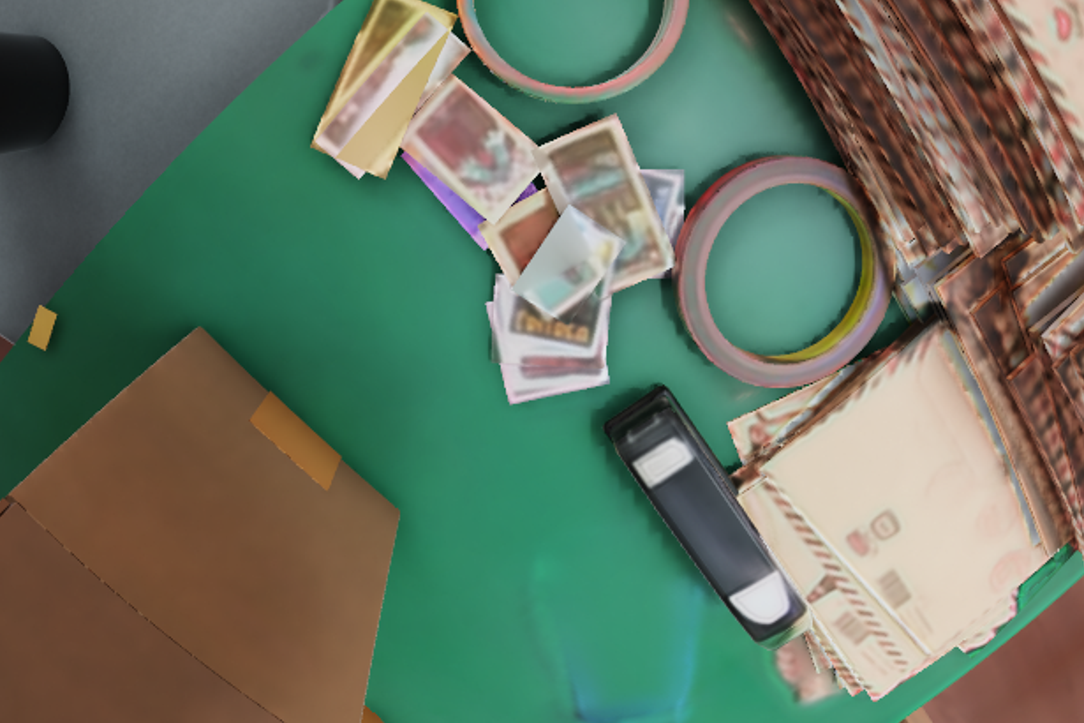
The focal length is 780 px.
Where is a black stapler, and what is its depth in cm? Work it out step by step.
Position in the image: (718, 547)
Opposite edges: (680, 543), (740, 502)
Apparent size = sqrt((740 - 680)^2 + (543 - 502)^2) = 73 px
Real size ≈ 3.0 cm
Depth = focal length * real size / apparent size = 780 * 3.0 / 73 = 32.1 cm
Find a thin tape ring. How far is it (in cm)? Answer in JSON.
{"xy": [691, 314], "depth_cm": 30.9}
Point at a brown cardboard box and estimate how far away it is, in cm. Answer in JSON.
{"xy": [187, 626], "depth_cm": 18.1}
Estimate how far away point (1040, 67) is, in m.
0.184
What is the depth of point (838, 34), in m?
0.246
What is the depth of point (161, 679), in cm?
16.0
